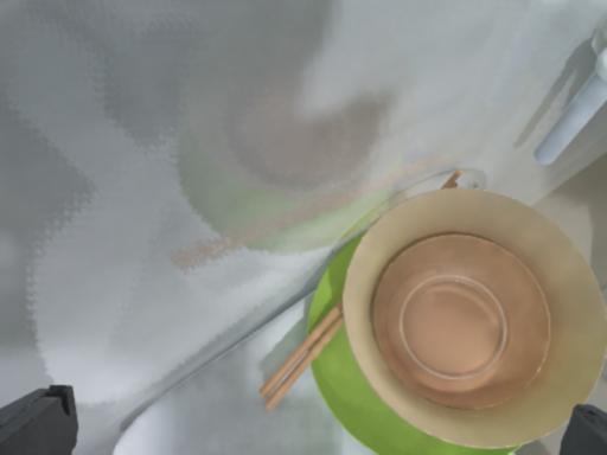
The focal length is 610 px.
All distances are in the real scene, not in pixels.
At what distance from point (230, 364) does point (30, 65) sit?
1.268 ft

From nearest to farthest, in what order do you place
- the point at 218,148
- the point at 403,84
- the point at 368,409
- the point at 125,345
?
1. the point at 218,148
2. the point at 403,84
3. the point at 125,345
4. the point at 368,409

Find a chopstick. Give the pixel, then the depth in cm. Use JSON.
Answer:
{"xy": [270, 382], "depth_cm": 44.6}

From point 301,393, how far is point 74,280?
0.921 ft

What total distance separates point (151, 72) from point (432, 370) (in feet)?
1.133

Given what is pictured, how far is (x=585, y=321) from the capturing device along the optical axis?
1.346ft

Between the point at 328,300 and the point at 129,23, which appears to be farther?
the point at 328,300

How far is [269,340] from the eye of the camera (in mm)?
496

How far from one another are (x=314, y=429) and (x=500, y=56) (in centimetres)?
30.7

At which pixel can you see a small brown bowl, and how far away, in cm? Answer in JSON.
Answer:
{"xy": [485, 352], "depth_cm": 45.1}

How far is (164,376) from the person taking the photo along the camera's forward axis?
0.482m

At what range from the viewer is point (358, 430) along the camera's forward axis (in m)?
0.444

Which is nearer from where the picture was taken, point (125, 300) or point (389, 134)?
point (125, 300)

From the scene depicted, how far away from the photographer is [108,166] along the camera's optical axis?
0.624 feet

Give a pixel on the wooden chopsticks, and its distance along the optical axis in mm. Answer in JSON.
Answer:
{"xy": [325, 337], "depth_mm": 452}

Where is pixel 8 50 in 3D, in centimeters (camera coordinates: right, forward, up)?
(-6.4, 13.0, 3.8)

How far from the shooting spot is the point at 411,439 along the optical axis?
454 mm

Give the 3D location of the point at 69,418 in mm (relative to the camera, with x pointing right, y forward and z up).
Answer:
(-36, 93, -30)

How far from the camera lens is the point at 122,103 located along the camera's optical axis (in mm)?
169

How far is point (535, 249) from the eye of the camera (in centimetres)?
43.9
